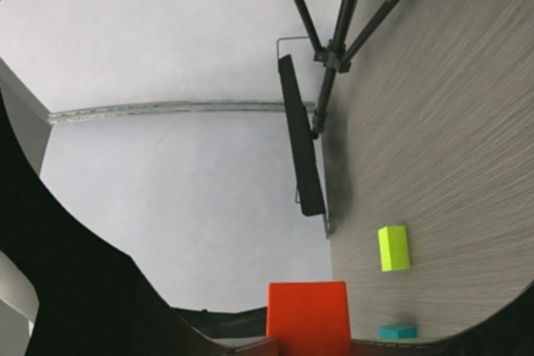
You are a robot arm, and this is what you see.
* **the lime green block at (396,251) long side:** 5 cm.
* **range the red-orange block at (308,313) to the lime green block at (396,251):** 25 cm.
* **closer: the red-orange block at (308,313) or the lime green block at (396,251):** The red-orange block.
